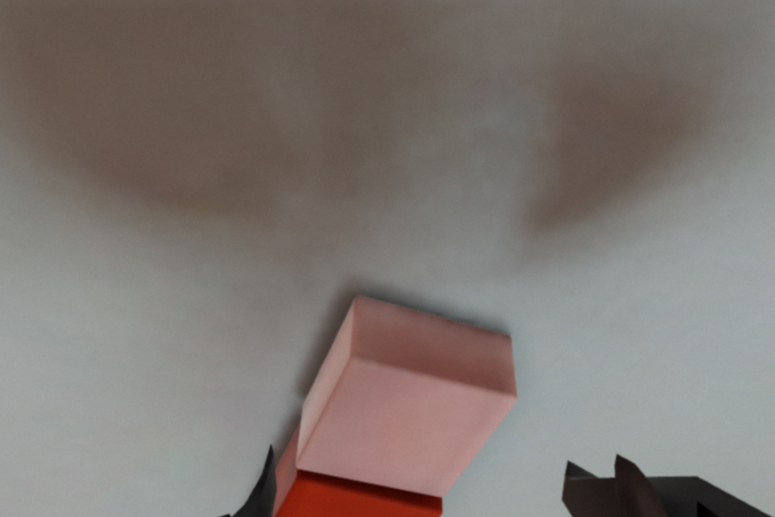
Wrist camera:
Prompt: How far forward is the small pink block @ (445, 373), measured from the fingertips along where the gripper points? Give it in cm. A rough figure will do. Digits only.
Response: 3

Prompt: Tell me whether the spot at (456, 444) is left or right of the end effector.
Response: right

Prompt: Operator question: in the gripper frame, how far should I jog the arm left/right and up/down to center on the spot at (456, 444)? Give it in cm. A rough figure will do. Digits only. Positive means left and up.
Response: -1, -2

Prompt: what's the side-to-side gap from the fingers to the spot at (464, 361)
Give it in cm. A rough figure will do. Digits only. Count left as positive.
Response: -1

